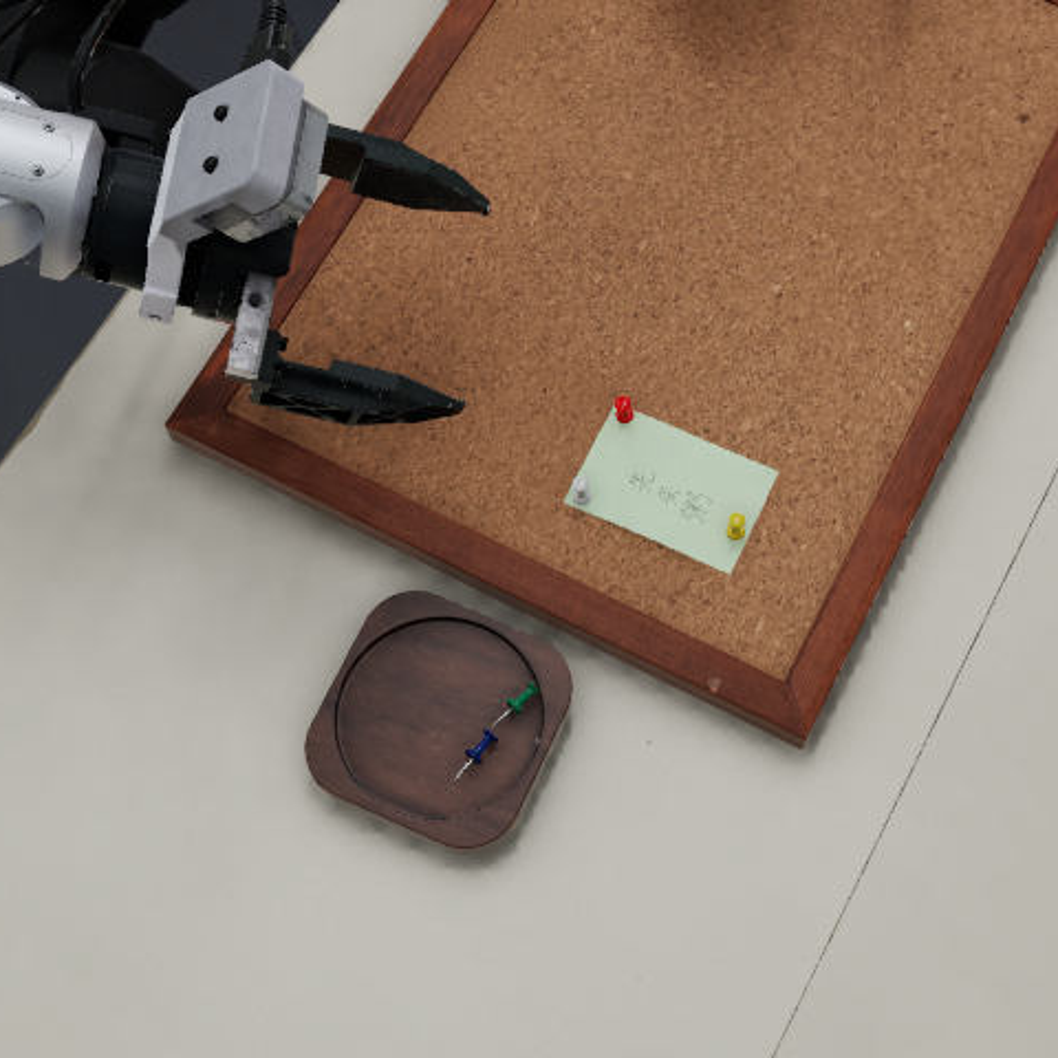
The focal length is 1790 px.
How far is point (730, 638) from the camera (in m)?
0.727
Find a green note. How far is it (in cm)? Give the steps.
Position in the image: (644, 455)
Opposite edges: (590, 451), (753, 522)
Apparent span = sqrt((753 - 590)**2 + (522 - 451)**2) = 178 px
True span ~ 7.5 cm
Depth = focal length * true span / apparent span = 1790 * 7.5 / 178 = 75.4 cm
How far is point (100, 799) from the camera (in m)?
0.711
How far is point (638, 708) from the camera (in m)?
0.730
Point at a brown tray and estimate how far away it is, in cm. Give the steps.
Position in the image: (413, 739)
Opposite edges: (390, 826), (486, 617)
Apparent span = sqrt((486 - 390)**2 + (826 - 617)**2) = 230 px
True span ~ 9.2 cm
Depth = focal length * true span / apparent span = 1790 * 9.2 / 230 = 71.6 cm
